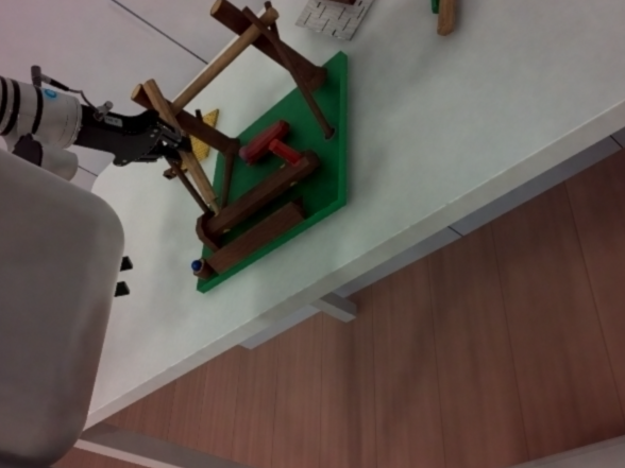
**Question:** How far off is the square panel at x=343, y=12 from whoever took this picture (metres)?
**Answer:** 0.853

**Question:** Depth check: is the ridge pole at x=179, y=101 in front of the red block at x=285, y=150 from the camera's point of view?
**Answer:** No

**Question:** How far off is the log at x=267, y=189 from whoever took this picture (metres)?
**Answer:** 0.756

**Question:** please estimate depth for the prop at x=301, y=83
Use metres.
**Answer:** 0.734

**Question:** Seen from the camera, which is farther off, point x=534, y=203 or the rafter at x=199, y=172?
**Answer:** point x=534, y=203

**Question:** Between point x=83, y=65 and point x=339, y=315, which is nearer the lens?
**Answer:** point x=83, y=65

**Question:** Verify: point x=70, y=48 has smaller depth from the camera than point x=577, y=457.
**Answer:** No

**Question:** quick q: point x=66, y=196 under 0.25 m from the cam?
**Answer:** No

